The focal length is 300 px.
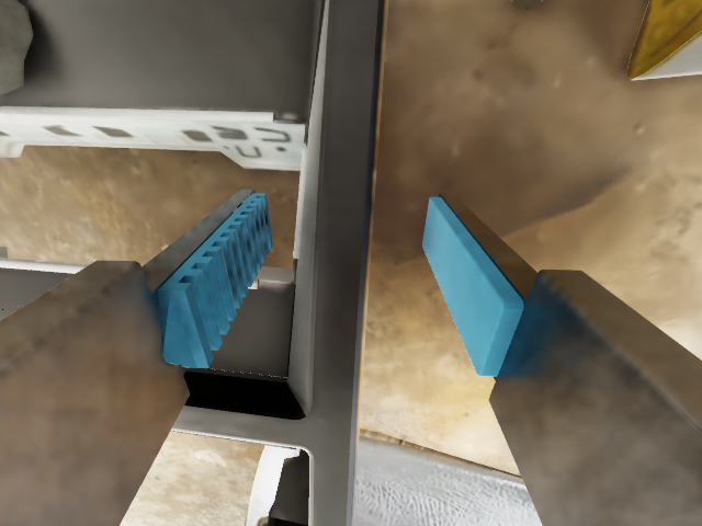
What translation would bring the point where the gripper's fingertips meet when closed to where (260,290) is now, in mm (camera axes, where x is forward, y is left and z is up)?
(9, 28, -21)

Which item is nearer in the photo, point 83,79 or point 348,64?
point 348,64

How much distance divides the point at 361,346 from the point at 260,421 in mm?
37

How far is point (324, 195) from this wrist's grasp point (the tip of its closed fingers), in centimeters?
1.3

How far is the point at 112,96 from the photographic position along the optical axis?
4.11 inches

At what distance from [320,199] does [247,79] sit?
5.3 centimetres

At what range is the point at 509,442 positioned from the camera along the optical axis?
4.5 cm

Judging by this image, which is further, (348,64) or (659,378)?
(348,64)

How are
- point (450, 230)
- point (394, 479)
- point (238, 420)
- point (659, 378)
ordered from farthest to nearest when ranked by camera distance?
point (394, 479), point (238, 420), point (450, 230), point (659, 378)

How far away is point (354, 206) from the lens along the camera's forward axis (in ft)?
0.252

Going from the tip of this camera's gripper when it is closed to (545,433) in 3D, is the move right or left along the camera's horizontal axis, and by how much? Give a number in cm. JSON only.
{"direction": "right", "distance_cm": 2.5}

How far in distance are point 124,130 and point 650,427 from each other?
6.22 inches

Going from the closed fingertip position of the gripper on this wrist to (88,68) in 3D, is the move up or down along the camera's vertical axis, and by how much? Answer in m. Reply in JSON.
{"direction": "up", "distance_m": 0.052}

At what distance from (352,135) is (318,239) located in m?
0.028

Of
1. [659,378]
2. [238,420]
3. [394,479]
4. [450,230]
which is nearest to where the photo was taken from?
[659,378]

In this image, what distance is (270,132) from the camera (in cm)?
10.7

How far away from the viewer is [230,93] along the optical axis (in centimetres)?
9.9

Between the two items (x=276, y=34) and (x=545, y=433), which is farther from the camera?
(x=276, y=34)

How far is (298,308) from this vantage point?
0.298 feet

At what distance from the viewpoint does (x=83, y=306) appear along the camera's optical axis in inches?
1.23

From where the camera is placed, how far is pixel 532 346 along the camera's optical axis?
0.040m

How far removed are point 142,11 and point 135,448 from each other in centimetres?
11.6

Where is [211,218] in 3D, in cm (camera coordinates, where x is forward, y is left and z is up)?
(6.5, 3.0, 1.0)

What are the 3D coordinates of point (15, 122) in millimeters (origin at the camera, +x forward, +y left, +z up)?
(116, 129, 54)

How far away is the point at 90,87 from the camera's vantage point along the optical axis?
10.3 centimetres

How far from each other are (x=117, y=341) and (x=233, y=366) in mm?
65

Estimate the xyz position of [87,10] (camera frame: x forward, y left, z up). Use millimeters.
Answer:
(91, 80, 77)
